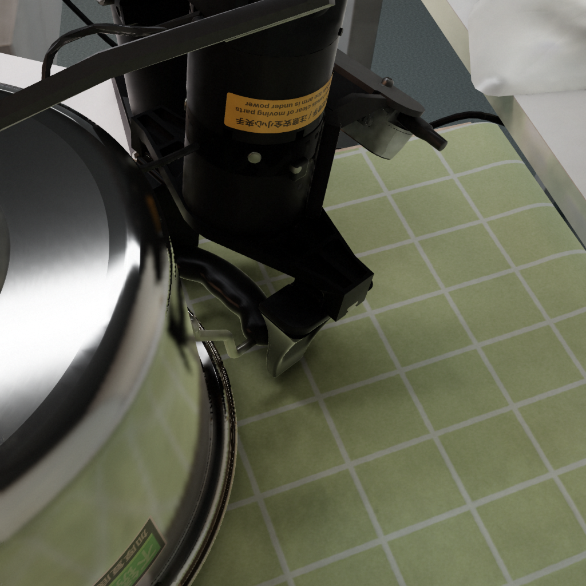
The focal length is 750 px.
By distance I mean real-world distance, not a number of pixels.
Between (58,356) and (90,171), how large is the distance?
2.79 inches

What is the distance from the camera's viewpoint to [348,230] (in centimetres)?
45.7

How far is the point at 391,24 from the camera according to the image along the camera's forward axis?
179.4 cm

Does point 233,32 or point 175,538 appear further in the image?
point 175,538

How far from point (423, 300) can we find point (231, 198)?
16.2cm

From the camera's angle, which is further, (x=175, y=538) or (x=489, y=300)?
(x=489, y=300)

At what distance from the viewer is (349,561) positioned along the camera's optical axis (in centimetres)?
34.6

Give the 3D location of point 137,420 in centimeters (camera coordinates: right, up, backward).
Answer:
(-4.5, -3.7, -21.7)

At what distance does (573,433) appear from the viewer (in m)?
0.389

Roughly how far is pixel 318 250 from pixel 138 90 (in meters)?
0.178

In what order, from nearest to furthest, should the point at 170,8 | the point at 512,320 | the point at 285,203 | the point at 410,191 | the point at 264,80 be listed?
the point at 264,80
the point at 285,203
the point at 170,8
the point at 512,320
the point at 410,191

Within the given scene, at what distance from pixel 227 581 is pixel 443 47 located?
5.340ft

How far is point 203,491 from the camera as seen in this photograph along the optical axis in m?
0.308

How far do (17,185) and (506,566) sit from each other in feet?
0.886

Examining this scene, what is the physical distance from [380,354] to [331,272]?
0.099 m

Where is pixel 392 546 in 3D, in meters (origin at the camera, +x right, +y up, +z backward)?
(0.046, -0.119, -0.351)

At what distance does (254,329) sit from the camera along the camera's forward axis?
1.230 ft

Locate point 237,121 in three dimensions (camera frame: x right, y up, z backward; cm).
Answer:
(-2.1, 6.4, -28.2)

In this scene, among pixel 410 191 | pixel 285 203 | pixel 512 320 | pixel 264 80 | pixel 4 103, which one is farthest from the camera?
pixel 410 191

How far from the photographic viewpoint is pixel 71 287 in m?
0.221

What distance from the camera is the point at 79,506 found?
206 millimetres

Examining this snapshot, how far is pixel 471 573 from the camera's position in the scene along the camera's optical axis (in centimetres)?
34.6

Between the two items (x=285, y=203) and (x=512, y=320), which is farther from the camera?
(x=512, y=320)
